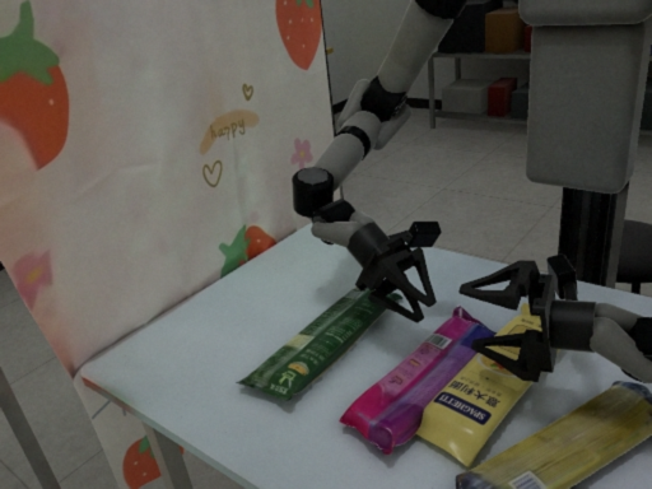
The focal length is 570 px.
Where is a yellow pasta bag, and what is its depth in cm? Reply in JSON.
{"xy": [490, 397], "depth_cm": 72.0}
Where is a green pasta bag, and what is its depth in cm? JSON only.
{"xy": [307, 359], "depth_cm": 83.5}
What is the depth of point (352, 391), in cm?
80.3
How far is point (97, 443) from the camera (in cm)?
179.6
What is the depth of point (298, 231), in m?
1.273
